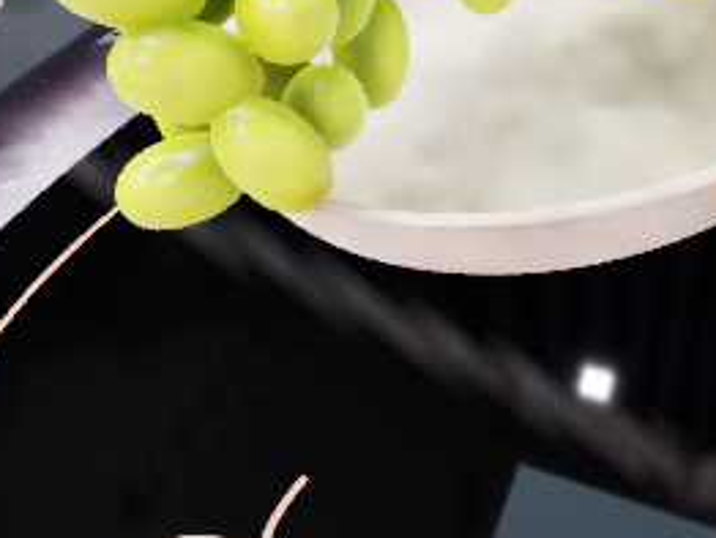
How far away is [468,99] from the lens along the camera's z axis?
0.220m

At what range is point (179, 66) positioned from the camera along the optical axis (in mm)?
117

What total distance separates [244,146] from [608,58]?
0.486 ft

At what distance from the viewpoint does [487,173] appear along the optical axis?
19.0 centimetres

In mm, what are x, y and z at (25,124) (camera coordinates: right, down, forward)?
(-620, -276, 1208)

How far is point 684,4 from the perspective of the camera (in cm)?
22.7

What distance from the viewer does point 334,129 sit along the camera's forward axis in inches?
5.55

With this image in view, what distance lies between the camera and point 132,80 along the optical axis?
0.117m

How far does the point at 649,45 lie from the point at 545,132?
57 millimetres

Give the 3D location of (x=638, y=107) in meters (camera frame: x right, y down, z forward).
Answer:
(0.085, -0.050, 0.195)

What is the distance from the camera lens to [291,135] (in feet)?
0.424

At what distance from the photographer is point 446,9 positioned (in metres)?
0.269

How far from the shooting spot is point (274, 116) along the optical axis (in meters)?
0.128

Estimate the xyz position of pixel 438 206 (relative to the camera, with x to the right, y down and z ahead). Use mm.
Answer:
(23, -19, 185)
